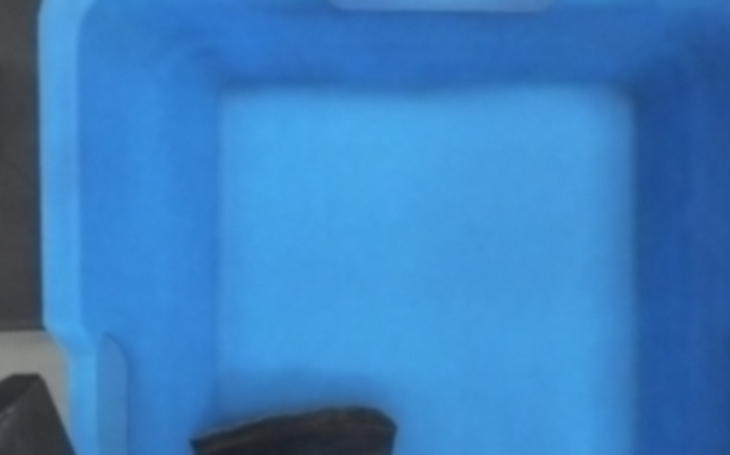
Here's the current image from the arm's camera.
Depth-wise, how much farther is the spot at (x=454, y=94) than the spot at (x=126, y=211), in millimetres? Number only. 42
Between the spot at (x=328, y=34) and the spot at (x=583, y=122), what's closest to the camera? spot at (x=328, y=34)
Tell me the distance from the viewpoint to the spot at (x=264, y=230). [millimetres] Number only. 254
